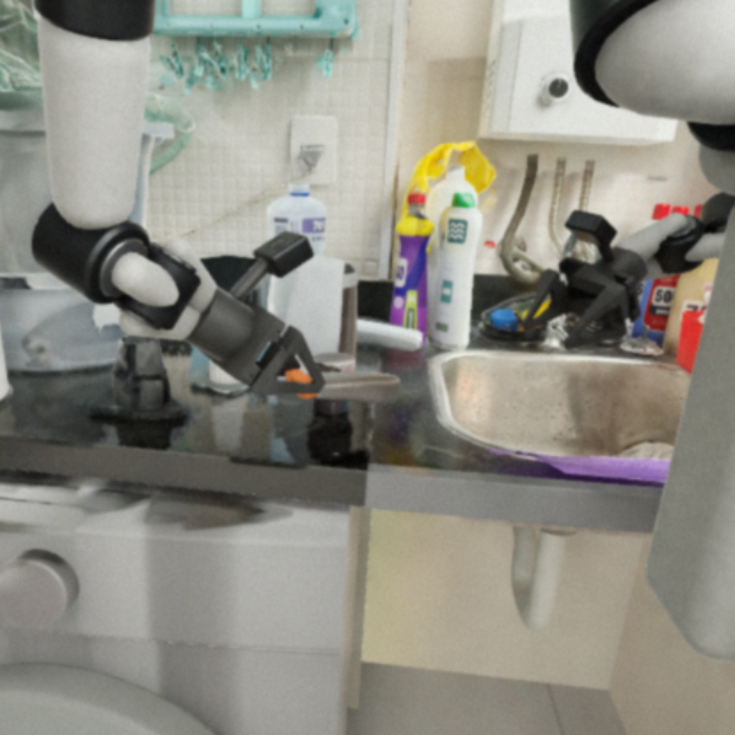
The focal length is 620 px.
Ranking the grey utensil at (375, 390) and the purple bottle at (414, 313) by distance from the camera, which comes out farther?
purple bottle

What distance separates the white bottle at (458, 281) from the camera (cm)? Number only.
106.1

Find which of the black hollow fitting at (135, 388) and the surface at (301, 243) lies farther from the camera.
black hollow fitting at (135, 388)

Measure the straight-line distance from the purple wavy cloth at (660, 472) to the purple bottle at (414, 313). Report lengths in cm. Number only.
53.7

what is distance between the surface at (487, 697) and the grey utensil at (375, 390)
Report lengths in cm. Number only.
122.4

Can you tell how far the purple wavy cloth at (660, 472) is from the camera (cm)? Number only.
61.5

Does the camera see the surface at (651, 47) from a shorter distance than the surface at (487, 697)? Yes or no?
yes

